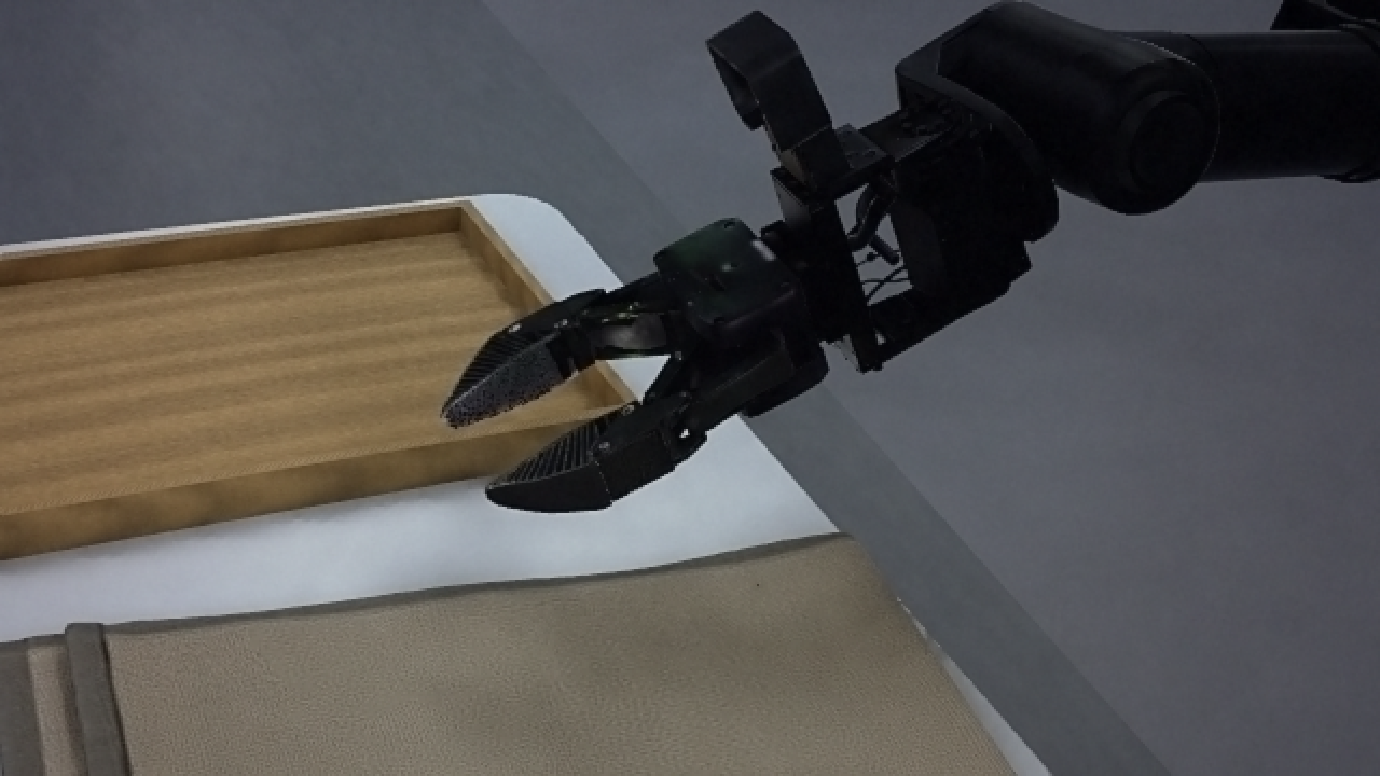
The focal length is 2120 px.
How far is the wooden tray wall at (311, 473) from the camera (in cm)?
108.0
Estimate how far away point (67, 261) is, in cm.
120.3
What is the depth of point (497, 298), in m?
1.239
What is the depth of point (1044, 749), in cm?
217.5
